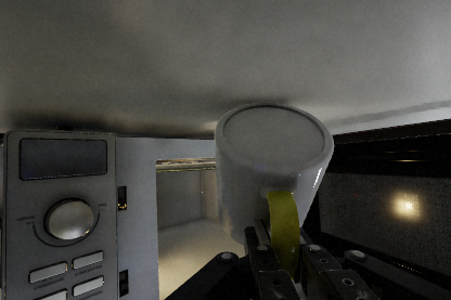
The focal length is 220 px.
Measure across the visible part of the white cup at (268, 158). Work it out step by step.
Physical size ≈ 12.1 cm
Opposite edges: (241, 244), (285, 105)
Size in the image = √((285 - 241)² + (244 - 105)²) = 146 px
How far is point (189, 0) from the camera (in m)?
0.064
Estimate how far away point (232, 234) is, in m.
0.188
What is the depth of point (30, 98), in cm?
14.5
